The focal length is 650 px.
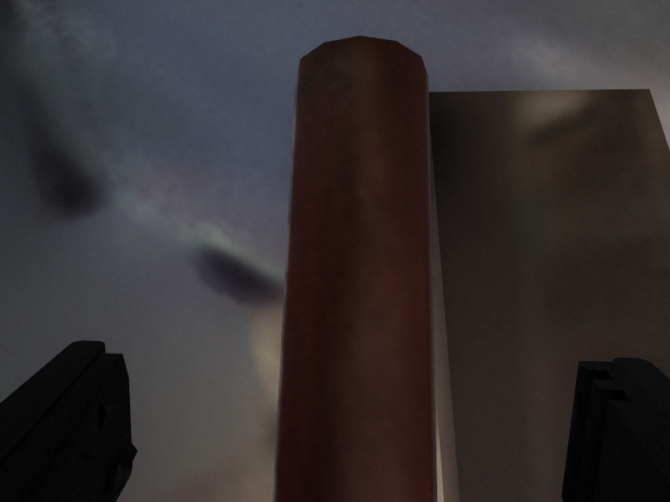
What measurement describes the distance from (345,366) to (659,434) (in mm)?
33

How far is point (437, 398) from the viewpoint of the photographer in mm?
109

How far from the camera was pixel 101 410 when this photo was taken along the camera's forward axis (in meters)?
0.062

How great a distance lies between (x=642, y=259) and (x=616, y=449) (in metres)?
0.052

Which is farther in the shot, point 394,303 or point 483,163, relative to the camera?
point 483,163

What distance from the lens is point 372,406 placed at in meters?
0.074

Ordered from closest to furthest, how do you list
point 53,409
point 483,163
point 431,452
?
point 53,409
point 431,452
point 483,163

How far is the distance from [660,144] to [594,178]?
0.042 ft

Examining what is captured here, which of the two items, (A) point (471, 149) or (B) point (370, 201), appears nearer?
(B) point (370, 201)

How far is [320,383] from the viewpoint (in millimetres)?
75

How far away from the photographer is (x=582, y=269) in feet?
0.329

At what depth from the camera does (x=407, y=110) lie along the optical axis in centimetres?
8.8

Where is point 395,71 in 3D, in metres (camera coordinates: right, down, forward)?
(0.008, -0.024, 0.088)

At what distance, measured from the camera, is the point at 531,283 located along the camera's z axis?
0.100 m

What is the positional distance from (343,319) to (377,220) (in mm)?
13

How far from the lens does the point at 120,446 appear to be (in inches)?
2.65

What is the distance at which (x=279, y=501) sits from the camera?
7.5 cm

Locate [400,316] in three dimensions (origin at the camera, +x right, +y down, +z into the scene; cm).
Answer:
(0.8, 0.8, 7.8)

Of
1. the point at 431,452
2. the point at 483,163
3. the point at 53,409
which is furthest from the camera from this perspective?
the point at 483,163

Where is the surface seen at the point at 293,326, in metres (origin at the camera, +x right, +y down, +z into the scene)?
(-0.005, 0.009, 0.081)

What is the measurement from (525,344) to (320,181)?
0.130 ft

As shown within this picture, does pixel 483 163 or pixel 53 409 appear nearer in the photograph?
pixel 53 409

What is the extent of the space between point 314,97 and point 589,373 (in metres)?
0.050
